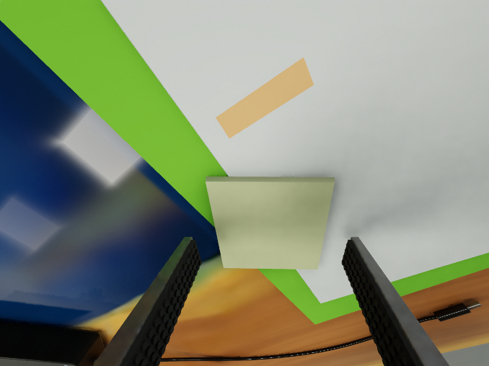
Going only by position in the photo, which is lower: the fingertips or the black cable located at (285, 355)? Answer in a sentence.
The black cable located at (285, 355) is lower in the photo.

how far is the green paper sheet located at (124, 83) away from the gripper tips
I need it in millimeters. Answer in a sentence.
The gap between the jaw tips and the green paper sheet located at (124, 83) is about 114 mm.

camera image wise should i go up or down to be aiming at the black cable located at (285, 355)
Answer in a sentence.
To point straight at the black cable located at (285, 355), the robot's hand shifts in its camera picture down.

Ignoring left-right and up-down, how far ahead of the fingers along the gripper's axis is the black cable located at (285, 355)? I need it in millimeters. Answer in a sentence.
The along-axis distance from the fingertips to the black cable located at (285, 355) works out to 7 mm.

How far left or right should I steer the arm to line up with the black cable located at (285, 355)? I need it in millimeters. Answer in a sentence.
The horizontal offset in the image from the tool tip to the black cable located at (285, 355) is 19 mm right.

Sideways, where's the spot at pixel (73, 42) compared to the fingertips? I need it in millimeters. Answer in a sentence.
Relative to the jaws, the side-to-side position of the spot at pixel (73, 42) is 88 mm left.

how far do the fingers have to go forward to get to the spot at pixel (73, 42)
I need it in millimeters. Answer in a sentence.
Along where the gripper points, the separation between its tips and the spot at pixel (73, 42) is 9 mm.

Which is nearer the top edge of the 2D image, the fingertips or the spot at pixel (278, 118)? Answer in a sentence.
The spot at pixel (278, 118) is closer to the top edge than the fingertips.

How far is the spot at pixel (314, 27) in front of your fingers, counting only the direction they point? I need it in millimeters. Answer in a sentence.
Ignoring sideways offset, the spot at pixel (314, 27) is ahead of the fingertips along the gripper's axis by 7 mm.

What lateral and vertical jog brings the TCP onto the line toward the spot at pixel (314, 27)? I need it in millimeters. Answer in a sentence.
The end effector points straight at the spot at pixel (314, 27) after shifting 18 mm right and 108 mm up.

